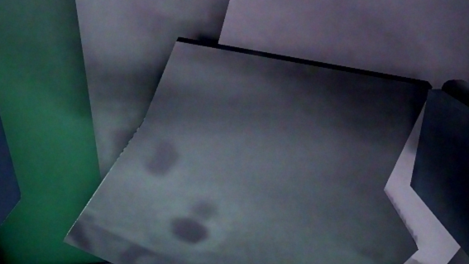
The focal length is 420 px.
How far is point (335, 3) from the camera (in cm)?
7.7
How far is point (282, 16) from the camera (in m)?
0.080
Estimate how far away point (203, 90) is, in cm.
8.6
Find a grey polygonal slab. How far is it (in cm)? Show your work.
Position in the image: (306, 232)
Endpoints: (144, 117), (410, 233)
Apparent size = √((410 − 144)² + (233 − 117)²) = 290 px
Real size ≈ 6.8 cm
Distance = focal length × real size / apparent size = 420 × 6.8 / 290 = 9.8 cm
